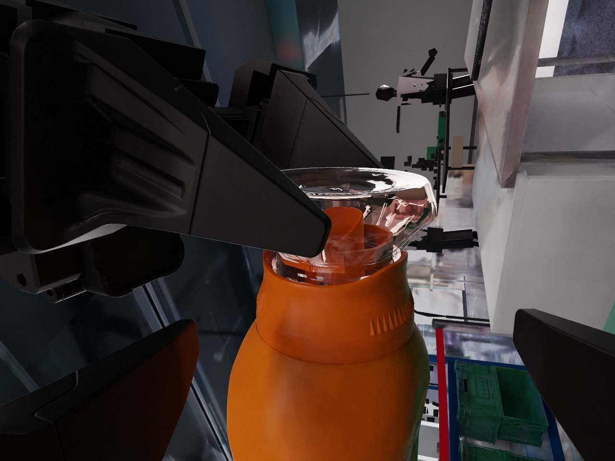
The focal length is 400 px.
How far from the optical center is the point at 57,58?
0.089m

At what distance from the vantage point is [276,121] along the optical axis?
179 millimetres

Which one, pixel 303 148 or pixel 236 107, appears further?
pixel 236 107

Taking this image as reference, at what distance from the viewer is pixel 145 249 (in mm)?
184

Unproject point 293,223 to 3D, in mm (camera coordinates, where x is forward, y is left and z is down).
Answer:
(99, 3, -2)

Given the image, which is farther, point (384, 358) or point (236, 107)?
point (236, 107)

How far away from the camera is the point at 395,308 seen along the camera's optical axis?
0.405 feet

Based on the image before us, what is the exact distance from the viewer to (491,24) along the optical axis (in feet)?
4.598

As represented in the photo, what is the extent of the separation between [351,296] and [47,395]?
0.076 metres

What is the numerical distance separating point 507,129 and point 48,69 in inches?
44.90

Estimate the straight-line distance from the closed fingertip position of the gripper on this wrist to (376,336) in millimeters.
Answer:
14

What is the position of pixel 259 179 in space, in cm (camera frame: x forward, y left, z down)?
(9.6, 1.2, -1.2)

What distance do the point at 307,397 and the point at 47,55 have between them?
0.356 feet

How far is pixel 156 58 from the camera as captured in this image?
148mm

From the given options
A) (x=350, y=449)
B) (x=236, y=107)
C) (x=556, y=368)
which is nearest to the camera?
(x=556, y=368)

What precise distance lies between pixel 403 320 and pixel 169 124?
89 mm

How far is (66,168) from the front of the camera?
0.102 meters

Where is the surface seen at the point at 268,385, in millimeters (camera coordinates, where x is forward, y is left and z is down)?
(123, 12, 48)

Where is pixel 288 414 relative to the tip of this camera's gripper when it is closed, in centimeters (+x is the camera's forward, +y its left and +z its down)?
(0.9, 1.8, 2.6)

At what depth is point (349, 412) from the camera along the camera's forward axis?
0.116 metres

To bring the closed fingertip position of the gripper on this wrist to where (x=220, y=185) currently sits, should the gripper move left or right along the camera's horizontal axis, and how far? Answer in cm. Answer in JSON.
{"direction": "left", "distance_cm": 3.4}

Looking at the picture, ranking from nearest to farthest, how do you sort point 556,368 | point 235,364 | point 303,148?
point 556,368 → point 235,364 → point 303,148

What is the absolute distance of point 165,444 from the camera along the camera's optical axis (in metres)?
0.088

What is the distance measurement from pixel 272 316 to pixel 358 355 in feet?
0.096

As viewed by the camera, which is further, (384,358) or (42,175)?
(384,358)

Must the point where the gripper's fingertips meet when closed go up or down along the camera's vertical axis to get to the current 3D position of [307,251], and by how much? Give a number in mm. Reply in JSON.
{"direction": "up", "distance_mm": 23}

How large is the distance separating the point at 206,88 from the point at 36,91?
8.3cm
